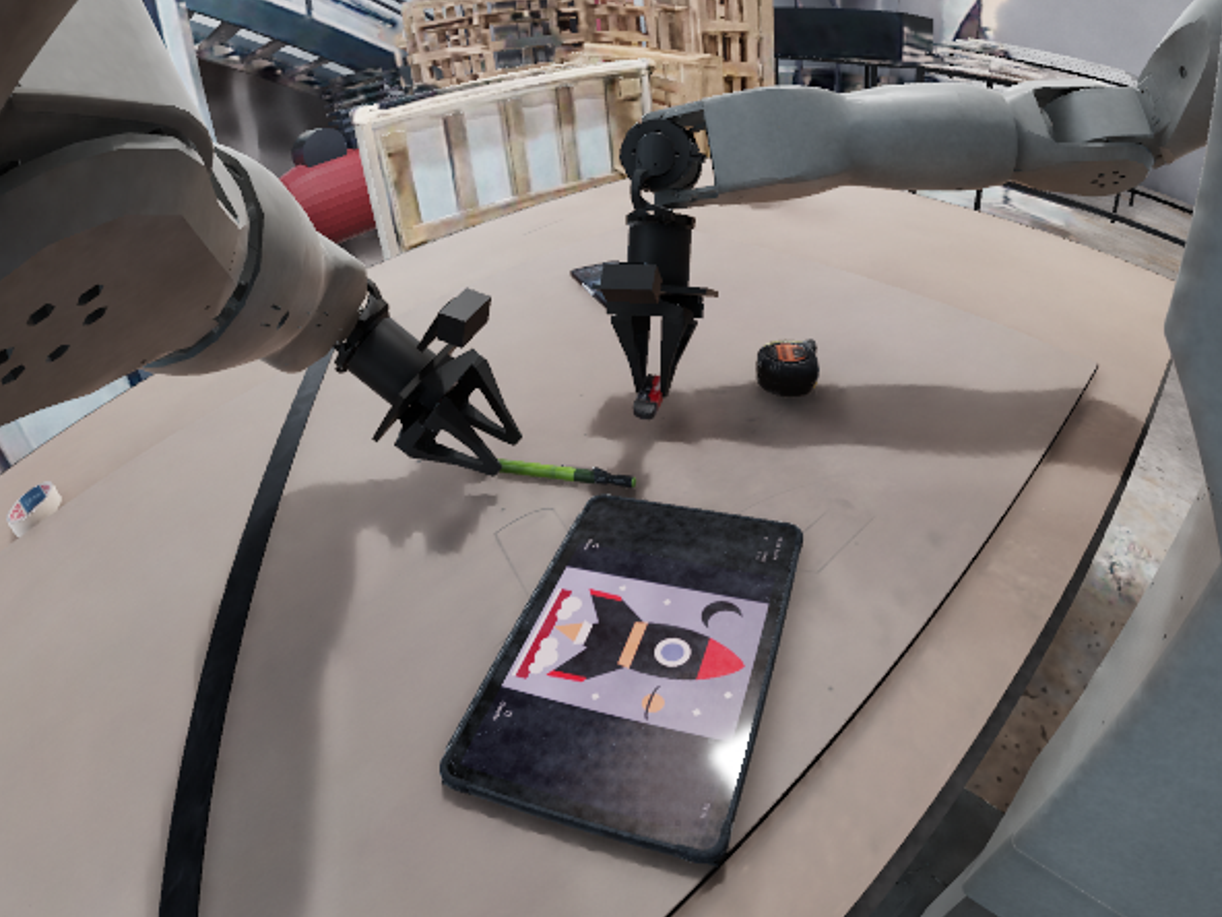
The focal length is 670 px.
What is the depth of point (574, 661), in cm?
40.7
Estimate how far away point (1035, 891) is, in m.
0.389
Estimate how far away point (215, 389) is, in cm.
80.6
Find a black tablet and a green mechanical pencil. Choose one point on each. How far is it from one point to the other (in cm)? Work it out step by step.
Black tablet: pixel (696, 626), depth ≈ 42.1 cm
Green mechanical pencil: pixel (535, 471), depth ≈ 56.1 cm
Offset in the image plane ≈ 16.9 cm
Depth offset = 56.1 - 42.1 = 14.0 cm
Straight-line distance = √(offset in the image plane² + depth offset²) = √(16.9² + 14.0²) = 21.9 cm
